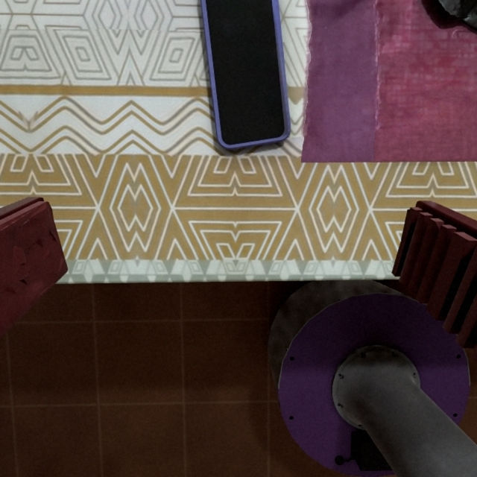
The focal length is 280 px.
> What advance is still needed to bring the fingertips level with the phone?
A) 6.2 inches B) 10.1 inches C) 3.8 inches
B
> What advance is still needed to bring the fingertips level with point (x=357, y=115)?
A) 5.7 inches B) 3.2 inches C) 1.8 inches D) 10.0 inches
D
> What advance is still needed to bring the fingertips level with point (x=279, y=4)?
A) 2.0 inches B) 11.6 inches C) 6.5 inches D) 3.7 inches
B
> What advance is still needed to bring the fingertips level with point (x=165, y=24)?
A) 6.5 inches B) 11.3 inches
B
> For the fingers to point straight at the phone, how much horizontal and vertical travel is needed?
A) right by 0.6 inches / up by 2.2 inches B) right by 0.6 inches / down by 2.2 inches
A
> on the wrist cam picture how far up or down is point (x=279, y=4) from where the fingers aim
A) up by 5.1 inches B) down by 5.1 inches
A
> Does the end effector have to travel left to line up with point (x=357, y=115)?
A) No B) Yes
A
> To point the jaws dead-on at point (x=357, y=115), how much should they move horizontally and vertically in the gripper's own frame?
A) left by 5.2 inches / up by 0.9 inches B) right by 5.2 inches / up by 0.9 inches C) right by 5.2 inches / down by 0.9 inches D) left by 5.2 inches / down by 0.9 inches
B
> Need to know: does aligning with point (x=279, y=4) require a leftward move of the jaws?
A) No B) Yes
A
